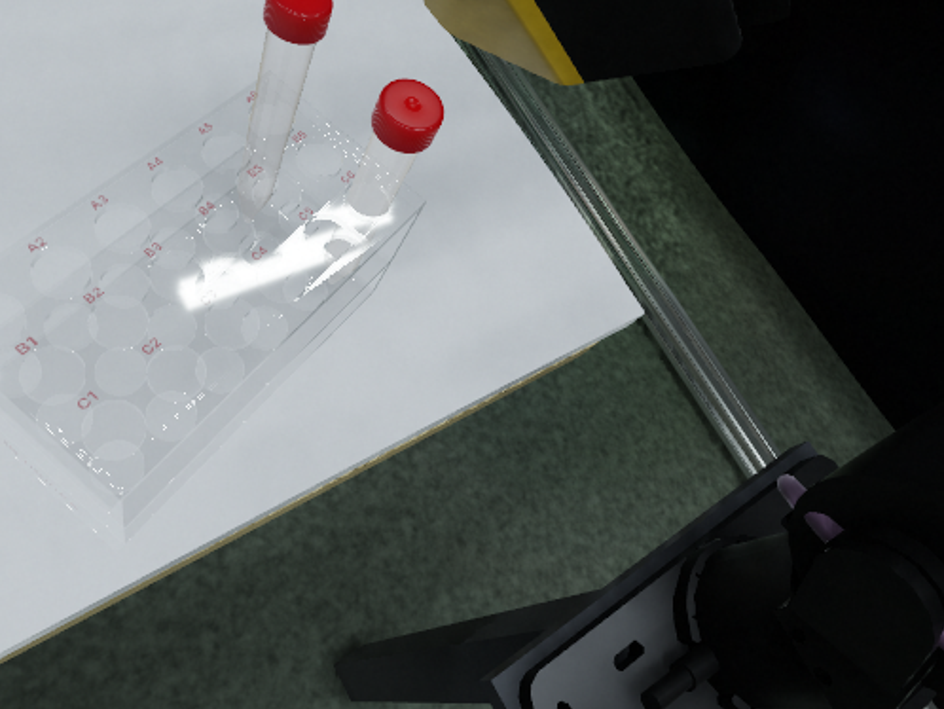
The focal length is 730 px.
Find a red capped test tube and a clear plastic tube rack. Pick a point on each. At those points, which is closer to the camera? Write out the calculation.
Red capped test tube: at (273, 90), depth ~ 25.2 cm
Clear plastic tube rack: at (135, 372), depth ~ 21.4 cm
Compare the depths: 21.4 < 25.2
Closer: clear plastic tube rack
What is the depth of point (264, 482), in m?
0.283
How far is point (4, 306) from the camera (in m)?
0.283
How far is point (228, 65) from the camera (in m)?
0.371
